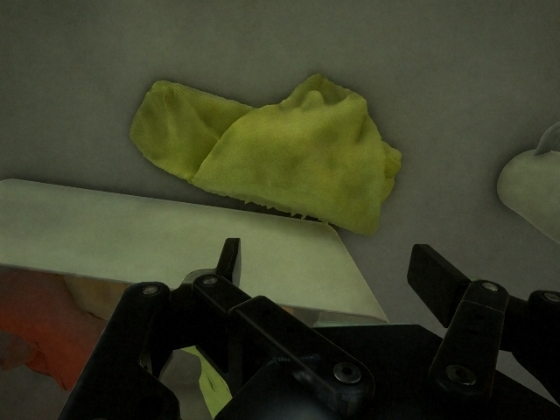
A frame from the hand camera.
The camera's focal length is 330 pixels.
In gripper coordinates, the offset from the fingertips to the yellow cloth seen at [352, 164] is 0.045 meters right, 0.019 meters up and 0.124 meters forward.
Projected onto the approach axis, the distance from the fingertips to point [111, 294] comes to 0.121 meters.
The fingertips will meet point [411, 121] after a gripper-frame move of 0.112 meters right, 0.051 meters up and 0.168 meters forward.
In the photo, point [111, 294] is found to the left of the gripper.
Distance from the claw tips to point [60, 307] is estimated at 0.277 meters.
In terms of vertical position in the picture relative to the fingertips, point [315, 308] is further down.
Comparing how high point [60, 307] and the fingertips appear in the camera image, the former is lower.
